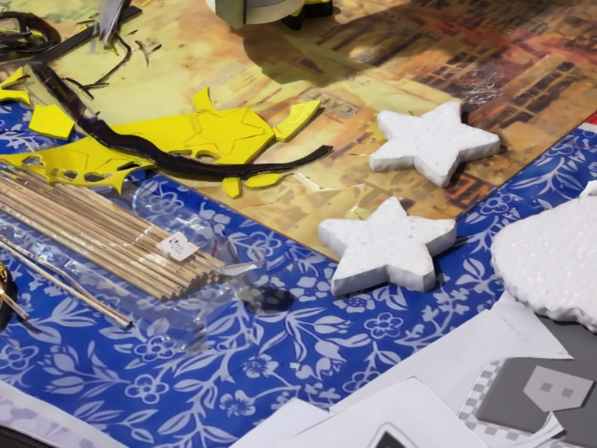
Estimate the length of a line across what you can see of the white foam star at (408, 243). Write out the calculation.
Actual span ~ 7.1 cm
Opposite edges: (329, 247), (453, 242)
Apparent span = sqrt((453 - 329)**2 + (247 - 242)**2) = 124 px
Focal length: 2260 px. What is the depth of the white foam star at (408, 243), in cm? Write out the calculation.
Distance = focal length * actual span / apparent span = 2260 * 7.1 / 124 = 129.4 cm
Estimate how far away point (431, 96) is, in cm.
141.8
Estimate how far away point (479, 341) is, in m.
1.224
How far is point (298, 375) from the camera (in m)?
1.214
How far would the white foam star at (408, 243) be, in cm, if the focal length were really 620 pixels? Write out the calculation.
Distance = focal length * actual span / apparent span = 620 * 7.1 / 124 = 35.5 cm
